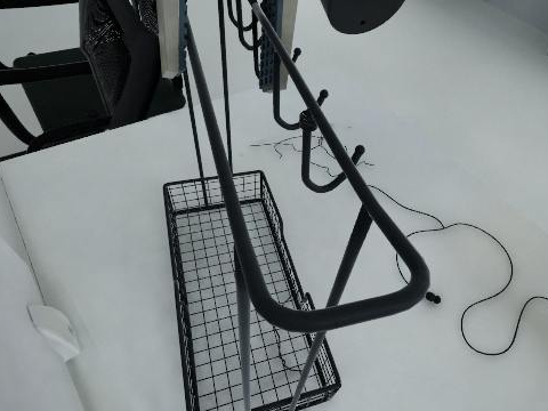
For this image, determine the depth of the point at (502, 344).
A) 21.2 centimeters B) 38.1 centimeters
B) 38.1 centimeters
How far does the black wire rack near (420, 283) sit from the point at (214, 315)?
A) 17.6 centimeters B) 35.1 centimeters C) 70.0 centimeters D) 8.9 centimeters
B) 35.1 centimeters
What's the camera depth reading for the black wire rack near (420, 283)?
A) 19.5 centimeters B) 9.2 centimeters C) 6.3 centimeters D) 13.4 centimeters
C) 6.3 centimeters
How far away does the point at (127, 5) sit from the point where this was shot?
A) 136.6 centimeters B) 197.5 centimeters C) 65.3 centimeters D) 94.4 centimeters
C) 65.3 centimeters
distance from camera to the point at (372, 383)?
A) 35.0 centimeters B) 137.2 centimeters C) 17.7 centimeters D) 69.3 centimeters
A) 35.0 centimeters
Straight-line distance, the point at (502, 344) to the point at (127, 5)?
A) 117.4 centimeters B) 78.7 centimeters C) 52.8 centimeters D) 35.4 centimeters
B) 78.7 centimeters
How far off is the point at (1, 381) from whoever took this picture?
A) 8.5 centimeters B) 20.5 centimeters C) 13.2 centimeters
B) 20.5 centimeters
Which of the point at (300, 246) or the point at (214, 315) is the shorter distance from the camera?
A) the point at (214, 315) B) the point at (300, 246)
A) the point at (214, 315)
